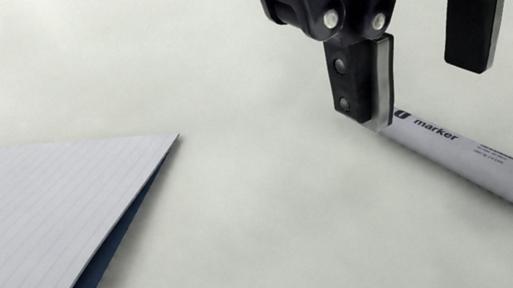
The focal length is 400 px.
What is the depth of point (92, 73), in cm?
35.4
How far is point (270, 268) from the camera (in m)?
0.167
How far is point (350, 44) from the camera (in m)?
0.127
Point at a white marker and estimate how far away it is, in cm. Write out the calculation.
Location: (479, 162)
Edge pixels: (460, 175), (476, 142)
Apparent size = sqrt((476 - 460)**2 + (175 - 142)**2) = 37 px
Real size ~ 1.7 cm
Depth = focal length * real size / apparent size = 400 * 1.7 / 37 = 18.4 cm
